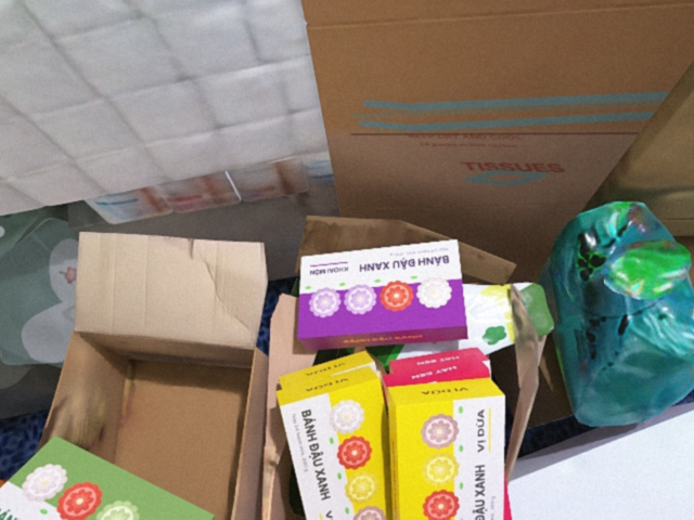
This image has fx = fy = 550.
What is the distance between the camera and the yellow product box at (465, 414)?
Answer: 26.3 inches
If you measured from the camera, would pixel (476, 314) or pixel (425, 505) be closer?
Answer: Pixel (425, 505)
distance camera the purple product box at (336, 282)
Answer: 31.7 inches
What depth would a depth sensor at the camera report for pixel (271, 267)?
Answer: 50.9 inches
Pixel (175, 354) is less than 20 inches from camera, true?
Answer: No
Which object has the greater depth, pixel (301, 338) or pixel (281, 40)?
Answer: Pixel (301, 338)
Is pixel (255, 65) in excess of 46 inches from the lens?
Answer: No
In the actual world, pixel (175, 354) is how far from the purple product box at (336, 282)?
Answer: 12.6 inches
